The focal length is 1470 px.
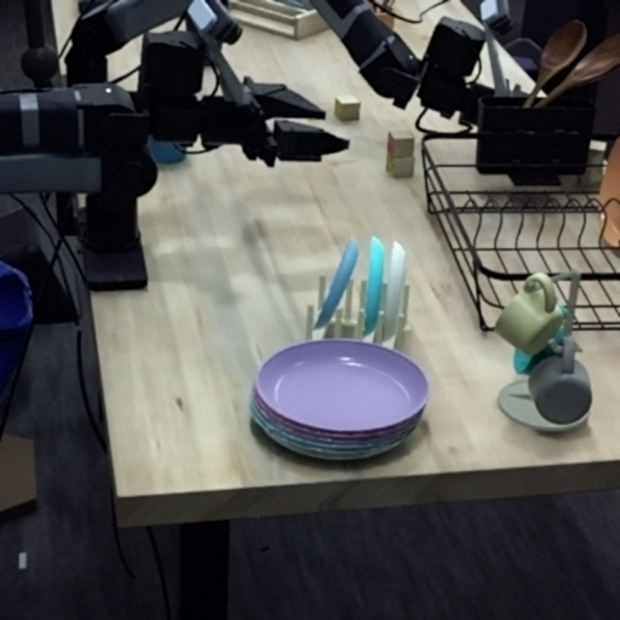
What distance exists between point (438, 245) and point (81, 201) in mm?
469

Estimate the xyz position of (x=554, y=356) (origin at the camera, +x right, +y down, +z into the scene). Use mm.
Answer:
(246, 47, 1485)

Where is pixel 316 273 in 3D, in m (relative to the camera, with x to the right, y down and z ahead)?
(0.008, -0.045, 1.780)

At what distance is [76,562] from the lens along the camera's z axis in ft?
8.558

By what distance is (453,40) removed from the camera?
6.568ft

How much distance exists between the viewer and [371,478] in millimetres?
1413

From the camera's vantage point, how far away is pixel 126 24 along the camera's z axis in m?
2.114

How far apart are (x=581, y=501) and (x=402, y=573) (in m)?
0.431

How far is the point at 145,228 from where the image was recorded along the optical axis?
186.5cm

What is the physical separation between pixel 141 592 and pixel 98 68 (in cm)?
92.4

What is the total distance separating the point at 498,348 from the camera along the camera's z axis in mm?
1642

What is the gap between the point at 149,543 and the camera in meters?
2.666

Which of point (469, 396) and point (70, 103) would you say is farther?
point (70, 103)

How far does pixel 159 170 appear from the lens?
202.6 cm

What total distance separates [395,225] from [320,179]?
16.7 centimetres

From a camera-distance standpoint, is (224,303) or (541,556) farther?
(541,556)

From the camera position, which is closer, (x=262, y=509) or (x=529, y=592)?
(x=262, y=509)
